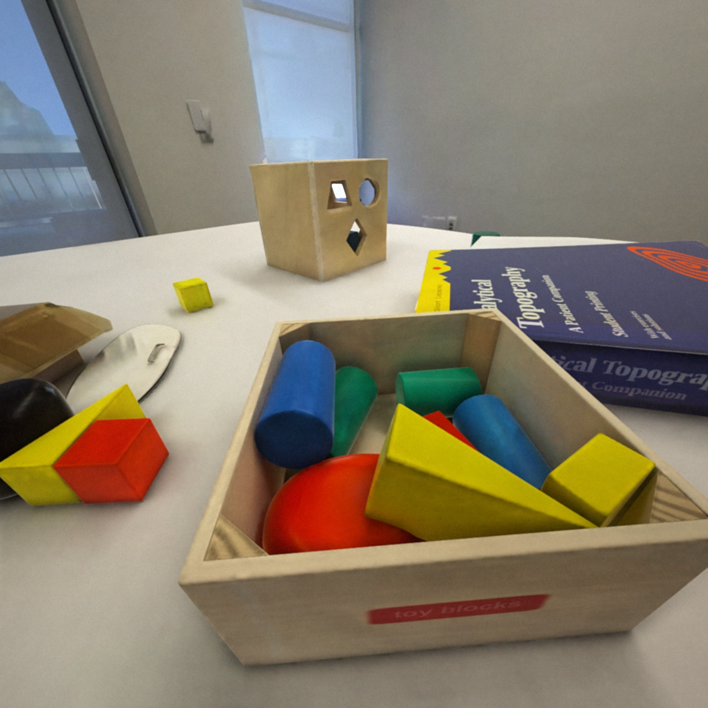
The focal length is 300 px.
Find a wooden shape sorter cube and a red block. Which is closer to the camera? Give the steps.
Wooden shape sorter cube: pixel (314, 235), depth ≈ 38.9 cm
Red block: pixel (133, 450), depth ≈ 14.6 cm
Comparison: 14.6 < 38.9
Closer: red block
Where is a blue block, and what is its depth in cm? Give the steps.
Position in the image: (307, 380)
Endpoints: (268, 393), (333, 417)
Size in pixels = √((333 - 268)² + (417 - 393)²) = 69 px
Physical size ≈ 2.8 cm
Distance from the camera = focal length · physical size / size in pixels = 300 · 2.8 / 69 = 12.2 cm
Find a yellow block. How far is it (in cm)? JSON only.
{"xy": [32, 461], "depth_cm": 13.7}
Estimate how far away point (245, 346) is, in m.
0.277
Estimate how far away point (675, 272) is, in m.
0.240
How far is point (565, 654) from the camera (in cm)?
9.9
